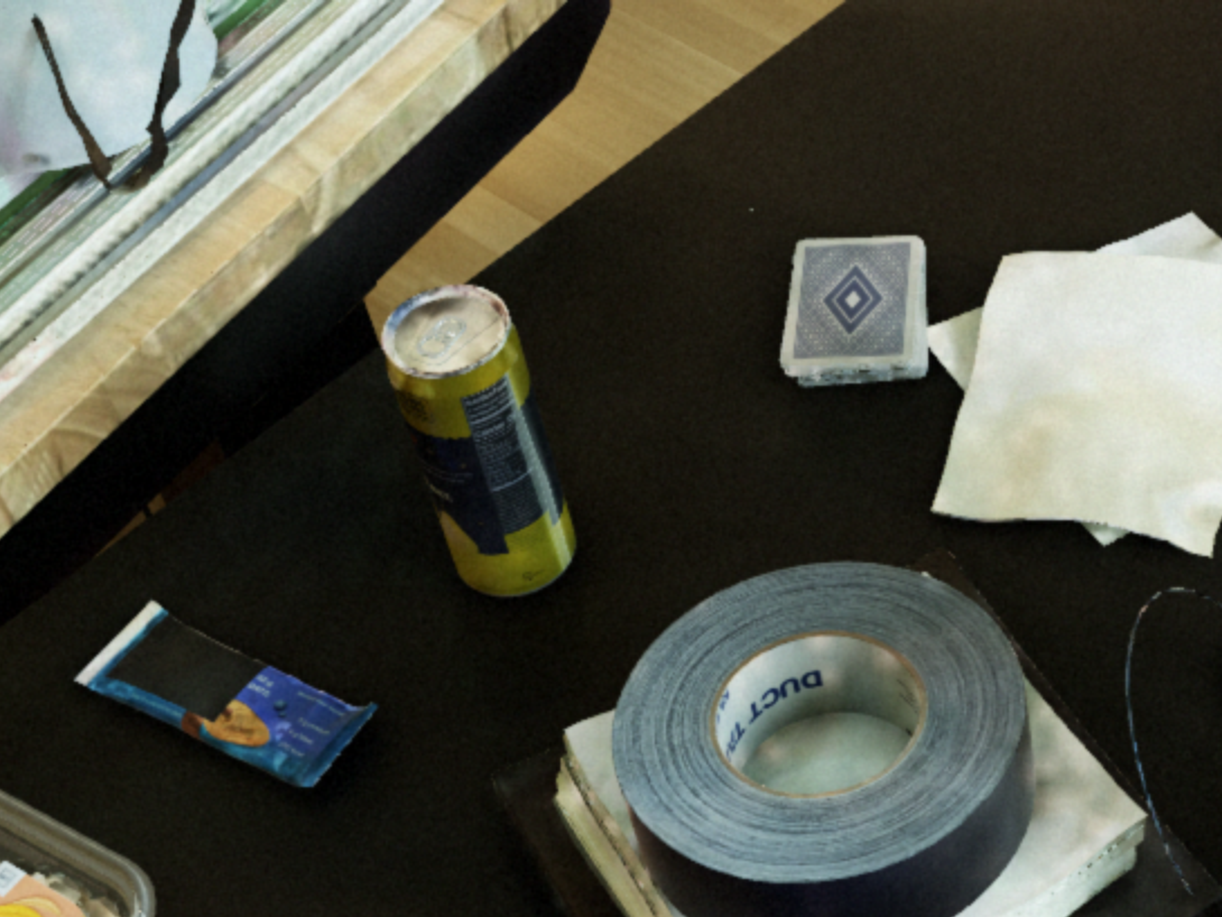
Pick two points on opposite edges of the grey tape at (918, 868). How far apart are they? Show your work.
Physical span ≈ 15.0 cm
Edges: (621, 788), (1031, 730)
Span in pixels = √((1031 − 621)² + (788 − 730)²) = 414 px
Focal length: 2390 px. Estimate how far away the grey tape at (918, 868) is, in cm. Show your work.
Depth = focal length × physical span ÷ span in pixels = 2390 × 15.0 ÷ 414 = 86.6 cm
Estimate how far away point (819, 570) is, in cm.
93.0
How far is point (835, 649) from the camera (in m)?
0.911
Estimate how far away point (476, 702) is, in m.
1.048
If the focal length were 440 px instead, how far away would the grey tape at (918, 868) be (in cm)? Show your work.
Depth = focal length × physical span ÷ span in pixels = 440 × 15.0 ÷ 414 = 15.9 cm
